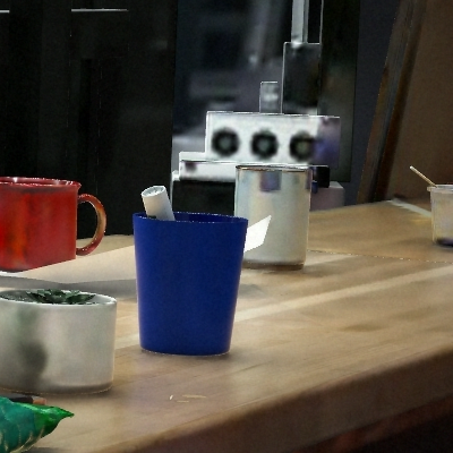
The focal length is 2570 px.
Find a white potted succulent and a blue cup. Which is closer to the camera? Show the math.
White potted succulent: at (65, 351), depth ≈ 157.3 cm
Blue cup: at (172, 281), depth ≈ 177.5 cm
Depths: 157.3 < 177.5
Closer: white potted succulent
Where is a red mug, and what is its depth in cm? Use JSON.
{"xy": [23, 230], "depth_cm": 226.3}
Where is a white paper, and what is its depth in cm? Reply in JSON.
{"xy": [101, 265], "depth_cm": 216.1}
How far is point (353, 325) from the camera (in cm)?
201.5
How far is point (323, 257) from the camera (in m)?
2.59
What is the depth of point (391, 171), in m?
3.45
